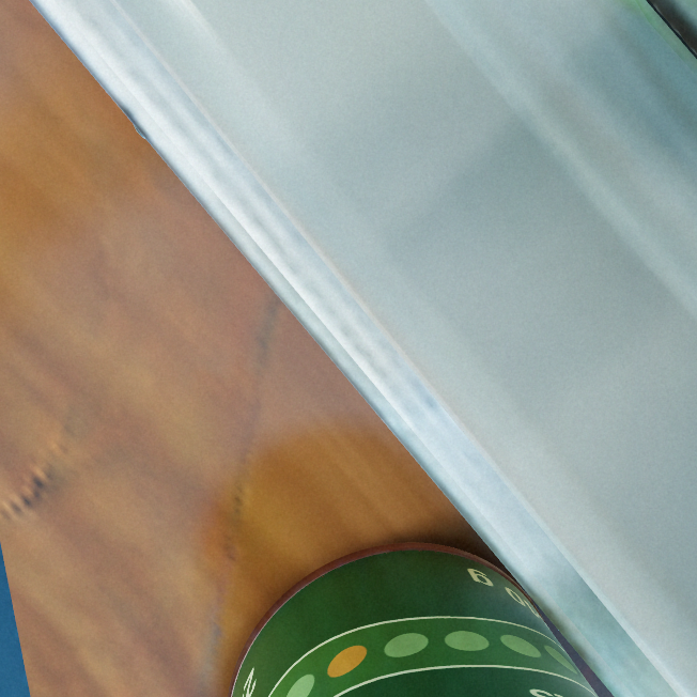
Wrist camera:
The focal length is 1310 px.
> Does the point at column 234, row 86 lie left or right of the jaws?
left
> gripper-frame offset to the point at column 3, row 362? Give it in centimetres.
8.2 to the left, 5.4 down, 13.9 forward
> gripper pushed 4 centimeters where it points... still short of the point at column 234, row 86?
Yes
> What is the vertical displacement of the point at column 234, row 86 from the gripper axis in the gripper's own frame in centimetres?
0.8 up
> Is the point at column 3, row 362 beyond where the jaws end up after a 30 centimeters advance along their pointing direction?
No
